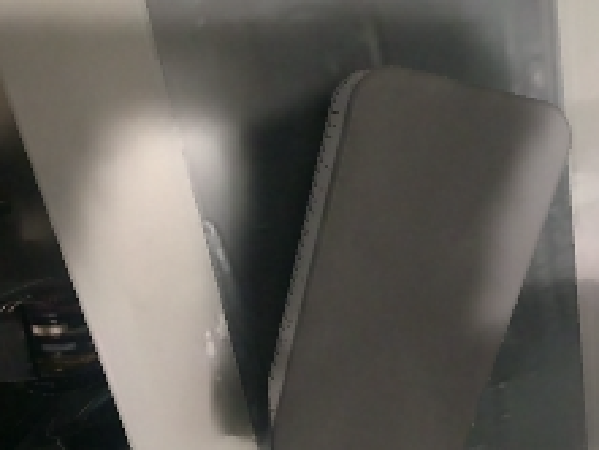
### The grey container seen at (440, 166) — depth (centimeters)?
Estimated at 18.4 cm.

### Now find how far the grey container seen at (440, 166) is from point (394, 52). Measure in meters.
Estimated: 0.073 m.

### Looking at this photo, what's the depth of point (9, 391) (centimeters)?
Close to 104.7 cm.

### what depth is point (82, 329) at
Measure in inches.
Close to 19.9 in.

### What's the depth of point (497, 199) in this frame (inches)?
Close to 7.3 in.

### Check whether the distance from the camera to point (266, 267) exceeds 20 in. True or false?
false

